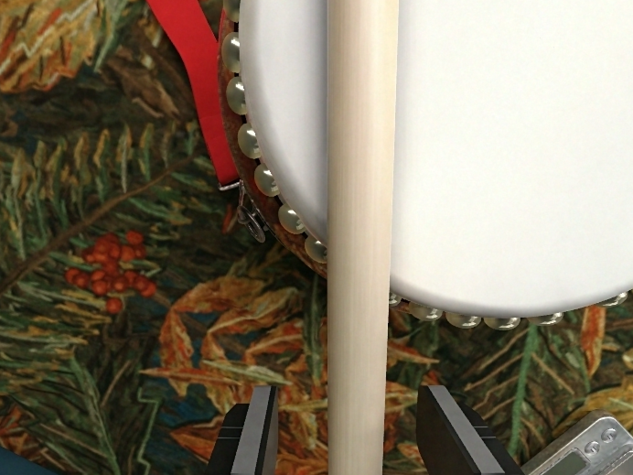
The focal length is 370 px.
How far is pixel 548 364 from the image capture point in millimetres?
238

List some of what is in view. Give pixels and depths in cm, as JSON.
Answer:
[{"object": "wooden drum stick", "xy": [357, 122], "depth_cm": 8.4}]

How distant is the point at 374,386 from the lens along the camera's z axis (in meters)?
0.095

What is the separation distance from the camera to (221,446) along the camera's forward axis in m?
0.091

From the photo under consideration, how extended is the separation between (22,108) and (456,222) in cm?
23.3

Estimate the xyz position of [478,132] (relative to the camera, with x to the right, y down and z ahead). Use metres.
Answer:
(0.043, -0.028, 0.101)

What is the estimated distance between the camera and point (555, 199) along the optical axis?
0.343 ft

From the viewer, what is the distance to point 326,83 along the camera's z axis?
3.82 inches

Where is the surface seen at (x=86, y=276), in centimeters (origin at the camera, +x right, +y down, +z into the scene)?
(-13.6, 2.3, 21.7)

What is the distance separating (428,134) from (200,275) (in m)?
0.163

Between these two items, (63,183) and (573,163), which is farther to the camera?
(63,183)

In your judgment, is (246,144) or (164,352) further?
(164,352)

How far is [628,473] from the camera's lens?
0.762 feet

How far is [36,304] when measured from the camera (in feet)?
0.720

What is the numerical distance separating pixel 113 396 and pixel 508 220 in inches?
9.64

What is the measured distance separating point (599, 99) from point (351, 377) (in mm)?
97

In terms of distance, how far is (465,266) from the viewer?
0.349 ft

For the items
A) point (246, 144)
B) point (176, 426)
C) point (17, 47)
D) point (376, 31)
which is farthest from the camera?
point (176, 426)
